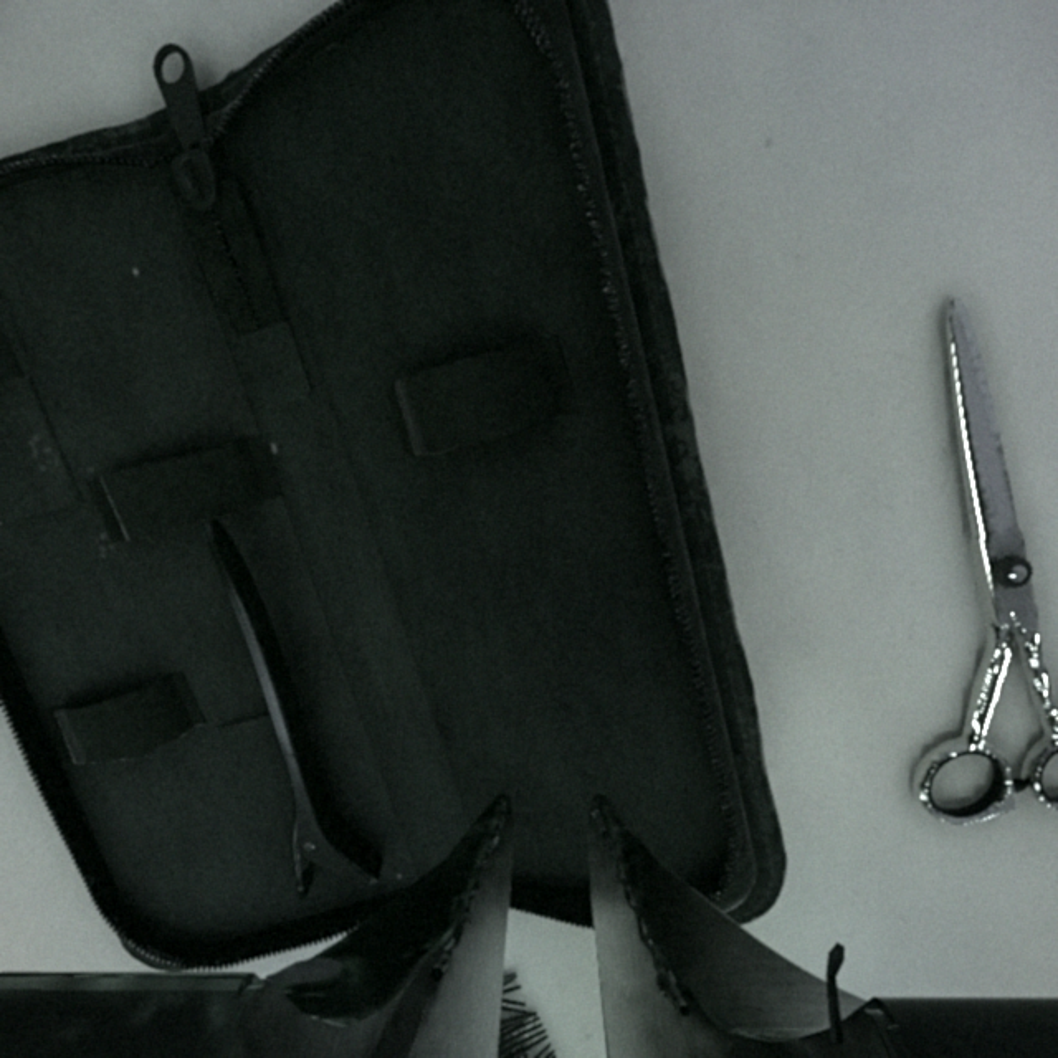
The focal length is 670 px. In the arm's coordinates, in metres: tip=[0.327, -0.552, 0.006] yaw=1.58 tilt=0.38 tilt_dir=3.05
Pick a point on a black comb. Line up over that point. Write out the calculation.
Black comb: at (506, 1032)
Spot straight below the gripper: (541, 701)
Gap right in the image ≈ -0.012 m
Gap up in the image ≈ -0.127 m
Image right, in the arm's axes = (cos(yaw), sin(yaw)) = (cos(1.58), sin(1.58)) = (-0.009, 1.000)
Image up, in the arm's axes = (-sin(yaw), cos(yaw)) = (-1.000, -0.009)
Move = gap right × image right + gap up × image up = -0.012 × (-0.009, 1.000) + (-0.127) × (-1.000, -0.009) = (0.127, -0.011) m
Target = tip + move = (0.327, -0.552) + (0.127, -0.011) = (0.454, -0.563) m
Distance to move = √(0.127² + (-0.011)²) = 0.127 m
Lined up before the move (within 0.02 m)? 0.127 ≥ 0.02, so no
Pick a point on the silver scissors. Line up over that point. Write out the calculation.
Silver scissors: at (987, 493)
Spot straight below the gripper: (541, 701)
Gap right in the image ≈ 0.118 m
Gap up in the image ≈ 0.048 m
Image right, in the arm's axes = (cos(yaw), sin(yaw)) = (cos(1.58), sin(1.58)) = (-0.009, 1.000)
Image up, in the arm's axes = (-sin(yaw), cos(yaw)) = (-1.000, -0.009)
Move = gap right × image right + gap up × image up = 0.118 × (-0.009, 1.000) + 0.048 × (-1.000, -0.009) = (-0.049, 0.118) m
Target = tip + move = (0.327, -0.552) + (-0.049, 0.118) = (0.278, -0.434) m
Distance to move = √((-0.049)² + 0.118²) = 0.128 m
Lined up before the move (within 0.02 m)? 0.128 ≥ 0.02, so no
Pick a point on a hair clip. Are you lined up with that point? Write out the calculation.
Hair clip: at (319, 814)
Spot straight below the gripper: (541, 701)
Gap right in the image ≈ -0.062 m
Gap up in the image ≈ -0.036 m
Image right, in the arm's axes = (cos(yaw), sin(yaw)) = (cos(1.58), sin(1.58)) = (-0.009, 1.000)
Image up, in the arm's axes = (-sin(yaw), cos(yaw)) = (-1.000, -0.009)
Move = gap right × image right + gap up × image up = -0.062 × (-0.009, 1.000) + (-0.036) × (-1.000, -0.009) = (0.037, -0.062) m
Target = tip + move = (0.327, -0.552) + (0.037, -0.062) = (0.364, -0.614) m
Distance to move = √(0.037² + (-0.062)²) = 0.072 m
Lined up (within 0.02 m)? 0.072 ≥ 0.02, so no
